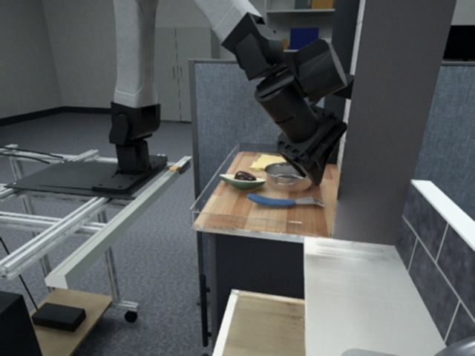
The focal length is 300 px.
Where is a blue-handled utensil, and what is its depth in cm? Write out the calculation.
Location: (312, 200)
Edge pixels: (248, 199), (324, 203)
Span in the image = sqrt((324 - 248)^2 + (203 - 199)^2) = 76 px
True span: about 13.1 cm
Distance from the camera = focal length * true span / span in the image = 300 * 13.1 / 76 = 51.7 cm
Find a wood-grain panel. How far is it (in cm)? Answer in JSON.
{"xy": [227, 315], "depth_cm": 44.0}
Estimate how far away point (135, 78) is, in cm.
51.8
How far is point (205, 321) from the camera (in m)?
0.564
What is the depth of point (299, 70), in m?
0.401
